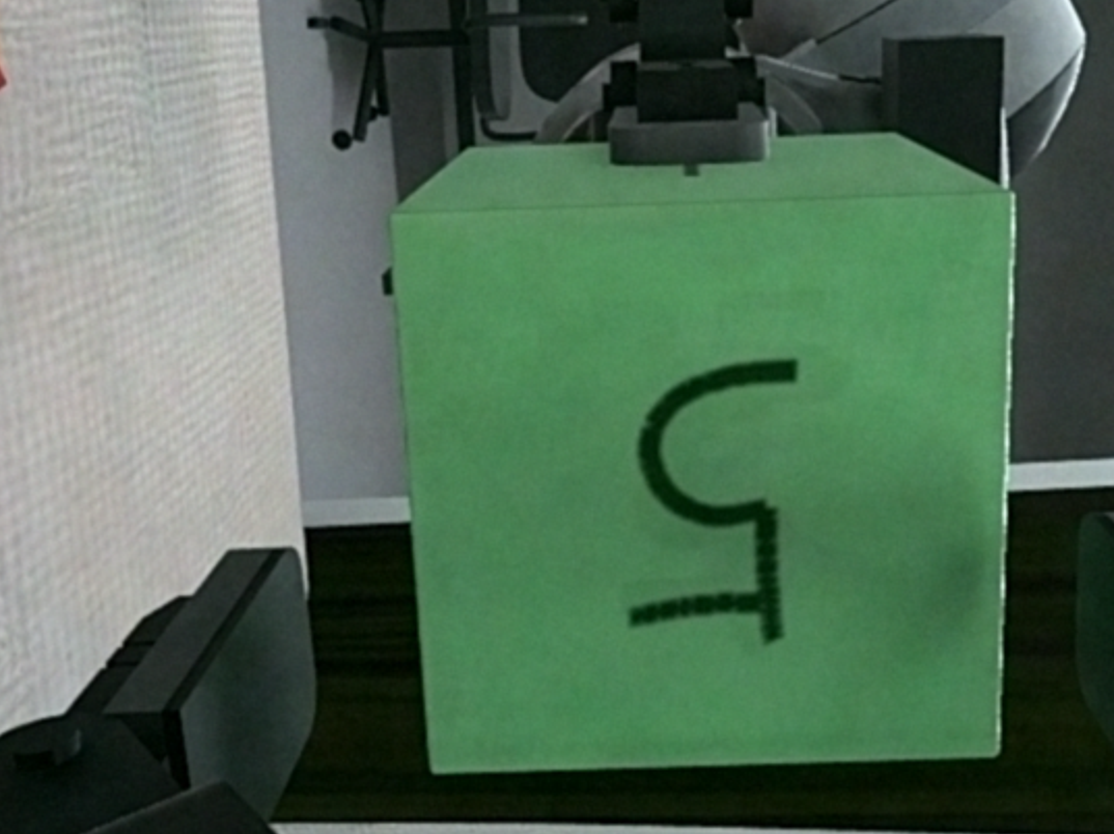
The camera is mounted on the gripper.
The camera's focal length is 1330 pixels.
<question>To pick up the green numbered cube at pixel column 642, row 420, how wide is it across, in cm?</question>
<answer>6.9 centimetres</answer>
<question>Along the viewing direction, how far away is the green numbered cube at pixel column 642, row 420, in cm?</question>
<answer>15.1 centimetres</answer>
